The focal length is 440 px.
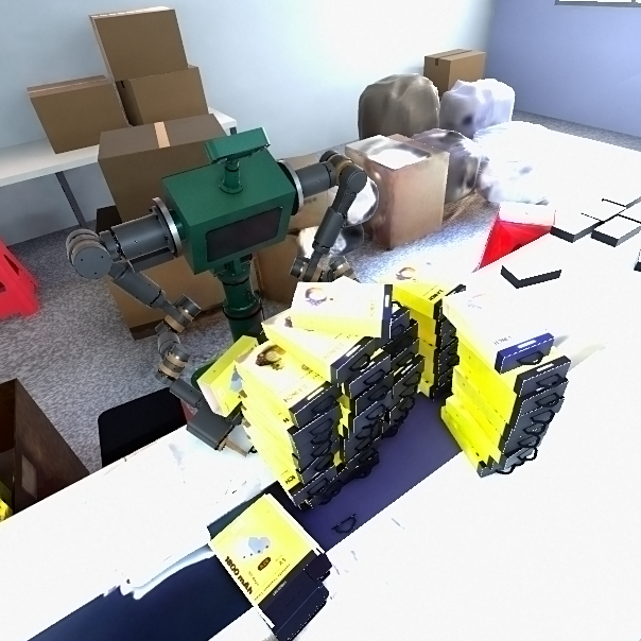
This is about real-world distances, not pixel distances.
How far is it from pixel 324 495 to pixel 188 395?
0.427 meters

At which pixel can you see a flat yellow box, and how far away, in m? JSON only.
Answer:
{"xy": [258, 565], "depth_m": 0.881}

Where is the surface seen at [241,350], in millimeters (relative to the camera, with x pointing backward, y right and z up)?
(-1028, -186, -71)

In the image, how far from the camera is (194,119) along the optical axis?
7.732 ft

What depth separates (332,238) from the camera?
1.445 m

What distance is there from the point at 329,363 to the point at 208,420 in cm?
47.9

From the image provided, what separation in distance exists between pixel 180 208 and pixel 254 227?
219mm

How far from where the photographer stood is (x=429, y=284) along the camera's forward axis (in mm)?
1046

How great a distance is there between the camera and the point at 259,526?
938 mm

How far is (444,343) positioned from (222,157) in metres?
0.685

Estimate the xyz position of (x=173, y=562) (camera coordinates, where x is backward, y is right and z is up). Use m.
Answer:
(-0.908, -0.303, -0.499)

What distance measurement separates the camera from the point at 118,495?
39.88 inches

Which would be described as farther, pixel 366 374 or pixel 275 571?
pixel 275 571

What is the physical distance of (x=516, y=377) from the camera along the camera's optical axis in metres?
0.763

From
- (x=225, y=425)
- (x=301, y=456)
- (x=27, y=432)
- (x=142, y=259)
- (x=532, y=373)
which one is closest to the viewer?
(x=532, y=373)

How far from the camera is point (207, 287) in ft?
8.307

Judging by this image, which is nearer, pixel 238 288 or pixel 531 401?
pixel 531 401

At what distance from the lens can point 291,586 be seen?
0.846 m
